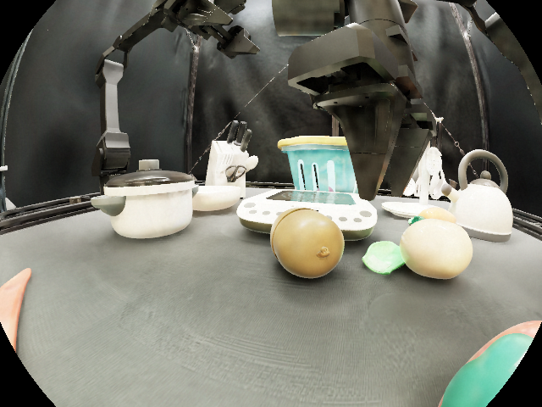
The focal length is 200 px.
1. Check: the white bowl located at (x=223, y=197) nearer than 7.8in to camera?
No
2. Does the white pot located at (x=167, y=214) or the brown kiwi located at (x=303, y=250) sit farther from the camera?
The white pot
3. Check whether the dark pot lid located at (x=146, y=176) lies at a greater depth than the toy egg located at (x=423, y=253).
Yes
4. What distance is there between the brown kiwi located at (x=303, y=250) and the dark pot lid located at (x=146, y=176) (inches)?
6.4in
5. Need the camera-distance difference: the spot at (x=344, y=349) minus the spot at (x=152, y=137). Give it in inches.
-21.9in
